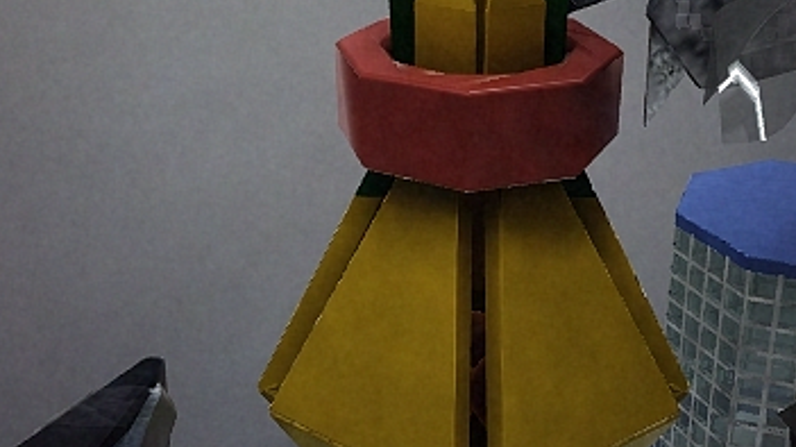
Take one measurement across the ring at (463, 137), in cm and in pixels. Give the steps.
Real span ≈ 2.8 cm
Edge pixels: (338, 103), (618, 106)
Span in pixels = sqrt((618 - 338)^2 + (106 - 103)^2) = 280 px
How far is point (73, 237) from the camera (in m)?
0.54
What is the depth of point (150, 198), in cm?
56.6
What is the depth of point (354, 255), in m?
0.10
